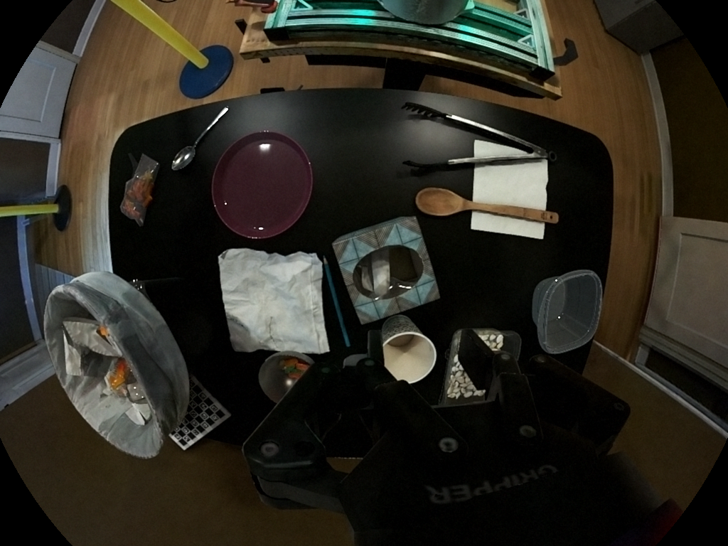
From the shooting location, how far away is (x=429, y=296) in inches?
13.79

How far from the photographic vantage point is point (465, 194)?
1.479 ft

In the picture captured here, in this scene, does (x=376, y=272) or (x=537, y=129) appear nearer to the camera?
(x=376, y=272)

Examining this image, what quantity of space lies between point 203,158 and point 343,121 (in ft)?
0.90

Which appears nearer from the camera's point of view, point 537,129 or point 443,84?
point 537,129

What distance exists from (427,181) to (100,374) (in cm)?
68.8

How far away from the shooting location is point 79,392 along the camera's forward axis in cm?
25.2

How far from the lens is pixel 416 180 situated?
447mm

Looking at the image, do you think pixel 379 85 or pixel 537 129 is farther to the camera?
pixel 379 85

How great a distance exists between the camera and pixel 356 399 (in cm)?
10.9

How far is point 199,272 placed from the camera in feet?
1.56

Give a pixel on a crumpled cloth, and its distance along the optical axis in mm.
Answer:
(256, 303), 485 mm

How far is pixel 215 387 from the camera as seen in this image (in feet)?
1.74

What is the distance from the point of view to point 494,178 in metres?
0.44

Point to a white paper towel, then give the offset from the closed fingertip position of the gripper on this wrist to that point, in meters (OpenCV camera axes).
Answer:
(500,186), offset (0.217, -0.201, 0.281)

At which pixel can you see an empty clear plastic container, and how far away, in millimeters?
(577, 321), 457 millimeters

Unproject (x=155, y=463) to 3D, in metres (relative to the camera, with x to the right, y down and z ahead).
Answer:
(-0.522, 0.477, 0.428)

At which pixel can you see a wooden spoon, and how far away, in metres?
(442, 203), 0.447 metres

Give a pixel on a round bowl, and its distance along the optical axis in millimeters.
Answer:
[273, 377], 496 millimeters

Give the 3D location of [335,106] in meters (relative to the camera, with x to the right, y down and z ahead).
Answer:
(-0.050, -0.289, 0.419)

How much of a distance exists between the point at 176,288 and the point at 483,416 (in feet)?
1.62

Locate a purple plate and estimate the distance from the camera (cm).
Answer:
[268,192], 44.3 cm

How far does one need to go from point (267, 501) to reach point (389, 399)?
0.05m
